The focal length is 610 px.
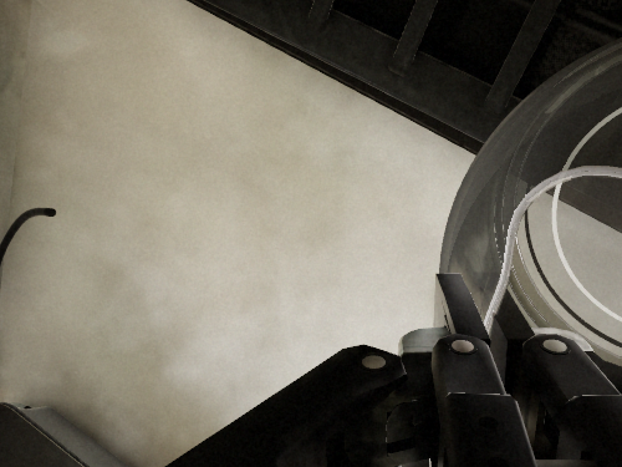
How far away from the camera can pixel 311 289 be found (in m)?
0.41

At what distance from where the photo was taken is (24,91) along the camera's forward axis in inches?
18.80

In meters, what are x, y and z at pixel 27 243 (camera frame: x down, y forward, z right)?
(0.009, 0.537, -0.246)

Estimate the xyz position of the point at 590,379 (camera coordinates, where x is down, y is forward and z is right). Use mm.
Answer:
(26, 109, 50)

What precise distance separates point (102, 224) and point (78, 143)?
0.212 feet

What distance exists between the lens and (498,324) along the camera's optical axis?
13.5 cm

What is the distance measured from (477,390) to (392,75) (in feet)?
0.75

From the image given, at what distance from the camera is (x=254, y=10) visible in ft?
1.09

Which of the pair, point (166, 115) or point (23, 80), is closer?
point (166, 115)

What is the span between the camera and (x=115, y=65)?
0.43 metres

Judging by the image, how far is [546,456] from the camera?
0.12 m

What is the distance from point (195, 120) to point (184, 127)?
0.01 meters

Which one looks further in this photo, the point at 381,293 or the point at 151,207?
the point at 151,207

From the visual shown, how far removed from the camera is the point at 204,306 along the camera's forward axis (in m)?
0.47

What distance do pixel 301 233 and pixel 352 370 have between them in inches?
11.41

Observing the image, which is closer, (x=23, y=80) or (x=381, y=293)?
(x=381, y=293)

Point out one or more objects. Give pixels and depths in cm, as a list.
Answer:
- stove (462,112): 29.7 cm

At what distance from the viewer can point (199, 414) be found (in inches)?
20.00
